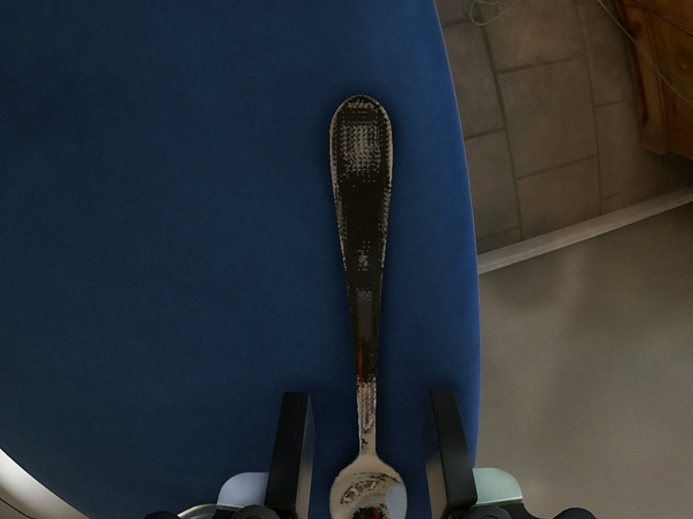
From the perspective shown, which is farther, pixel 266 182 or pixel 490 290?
pixel 490 290

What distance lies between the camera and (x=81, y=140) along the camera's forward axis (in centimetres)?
7.7

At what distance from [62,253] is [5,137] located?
41 millimetres

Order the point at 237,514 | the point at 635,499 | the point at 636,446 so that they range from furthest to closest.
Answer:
the point at 636,446 > the point at 635,499 > the point at 237,514

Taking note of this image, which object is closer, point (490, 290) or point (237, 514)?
point (237, 514)

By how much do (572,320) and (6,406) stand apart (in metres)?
0.961

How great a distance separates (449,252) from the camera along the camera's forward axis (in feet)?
0.290

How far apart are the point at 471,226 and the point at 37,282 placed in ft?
0.452

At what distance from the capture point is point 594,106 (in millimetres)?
882

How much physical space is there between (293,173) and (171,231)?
0.036 metres

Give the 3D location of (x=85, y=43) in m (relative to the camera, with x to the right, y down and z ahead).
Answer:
(-0.064, -0.053, 0.066)

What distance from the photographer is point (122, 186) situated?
0.083 m

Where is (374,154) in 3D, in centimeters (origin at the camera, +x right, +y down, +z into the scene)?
(0.6, -2.2, 7.6)

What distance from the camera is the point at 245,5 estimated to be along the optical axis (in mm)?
64

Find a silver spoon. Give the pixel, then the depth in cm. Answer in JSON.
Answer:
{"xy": [366, 165], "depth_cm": 7.7}

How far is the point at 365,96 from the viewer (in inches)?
2.68

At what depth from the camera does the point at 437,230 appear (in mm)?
86

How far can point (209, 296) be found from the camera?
0.319 ft
